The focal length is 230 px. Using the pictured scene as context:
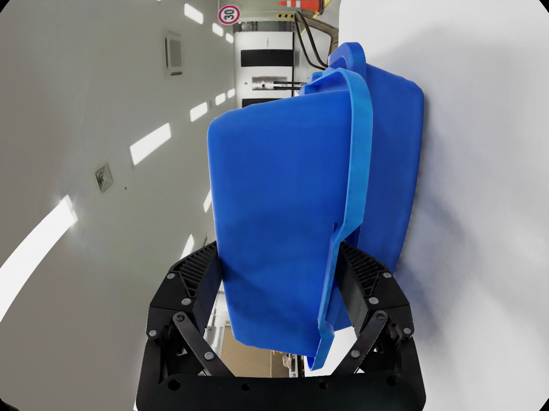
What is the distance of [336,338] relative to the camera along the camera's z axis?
417 millimetres

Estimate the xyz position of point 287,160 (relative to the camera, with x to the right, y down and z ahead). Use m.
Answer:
(0.006, -0.022, 0.111)

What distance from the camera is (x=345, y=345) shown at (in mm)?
358

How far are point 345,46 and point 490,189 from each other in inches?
5.38

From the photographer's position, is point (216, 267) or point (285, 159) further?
point (216, 267)

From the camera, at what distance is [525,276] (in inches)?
2.55

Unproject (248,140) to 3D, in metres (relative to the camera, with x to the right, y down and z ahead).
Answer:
(-0.013, -0.032, 0.110)

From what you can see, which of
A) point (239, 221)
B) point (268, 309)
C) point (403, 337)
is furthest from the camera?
point (268, 309)

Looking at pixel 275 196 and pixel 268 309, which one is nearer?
pixel 275 196

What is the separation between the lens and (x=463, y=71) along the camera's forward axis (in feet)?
0.34

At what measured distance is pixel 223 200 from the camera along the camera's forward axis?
4.95 inches

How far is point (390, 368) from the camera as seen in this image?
0.07 metres

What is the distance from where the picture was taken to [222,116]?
114 mm

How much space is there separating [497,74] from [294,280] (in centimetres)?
18.4

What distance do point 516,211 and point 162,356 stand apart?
0.19 m

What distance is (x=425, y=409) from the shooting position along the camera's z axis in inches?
4.42

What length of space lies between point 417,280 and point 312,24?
1981 mm
